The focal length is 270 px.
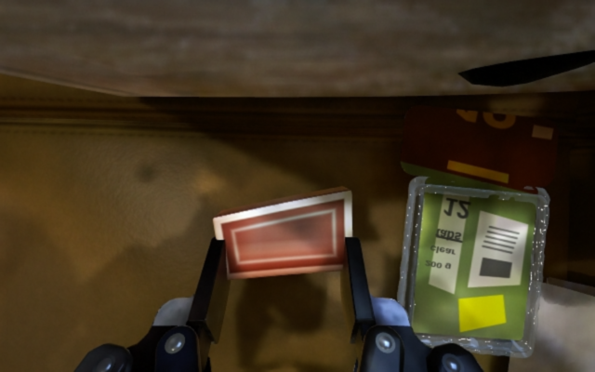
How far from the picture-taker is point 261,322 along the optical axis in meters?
0.164

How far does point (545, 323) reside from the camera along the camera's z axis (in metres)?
0.165

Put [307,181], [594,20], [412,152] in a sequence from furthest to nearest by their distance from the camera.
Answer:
1. [307,181]
2. [412,152]
3. [594,20]

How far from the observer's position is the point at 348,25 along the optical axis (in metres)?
0.043

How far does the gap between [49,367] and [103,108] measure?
0.555 feet

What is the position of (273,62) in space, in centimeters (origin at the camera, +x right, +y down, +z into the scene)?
(-0.6, -3.2, 6.8)

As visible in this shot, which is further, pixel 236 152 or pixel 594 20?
pixel 236 152

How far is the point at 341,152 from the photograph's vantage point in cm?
18.2

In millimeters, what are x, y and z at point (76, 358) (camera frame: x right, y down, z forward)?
(-138, 108, 165)

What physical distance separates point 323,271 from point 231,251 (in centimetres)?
4.2

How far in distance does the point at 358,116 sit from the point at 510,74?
0.113 metres

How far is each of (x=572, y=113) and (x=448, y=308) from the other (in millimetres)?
181

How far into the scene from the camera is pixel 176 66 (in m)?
0.072

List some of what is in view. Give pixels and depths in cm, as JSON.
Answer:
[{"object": "green blister pack", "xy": [467, 180], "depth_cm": 15.8}]

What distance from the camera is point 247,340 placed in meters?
0.163

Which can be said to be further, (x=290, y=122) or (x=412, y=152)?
(x=290, y=122)

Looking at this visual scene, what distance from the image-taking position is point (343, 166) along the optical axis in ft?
0.593

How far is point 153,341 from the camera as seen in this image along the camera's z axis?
0.087m
